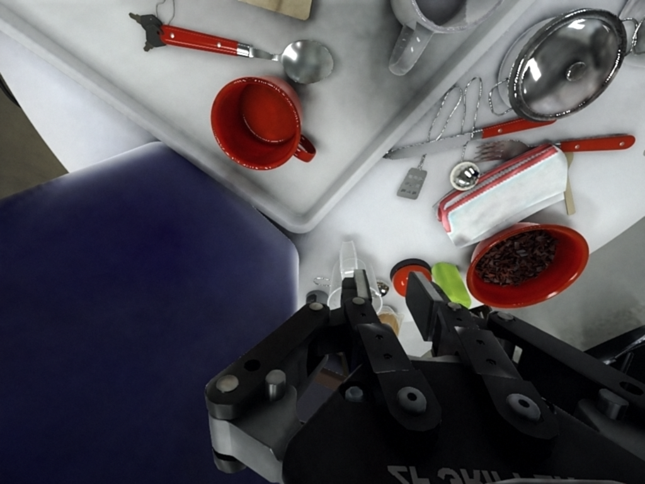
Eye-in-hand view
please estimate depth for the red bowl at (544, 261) 43.6 cm
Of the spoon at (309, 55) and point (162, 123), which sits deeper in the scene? Point (162, 123)
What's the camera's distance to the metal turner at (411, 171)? 39.5 cm
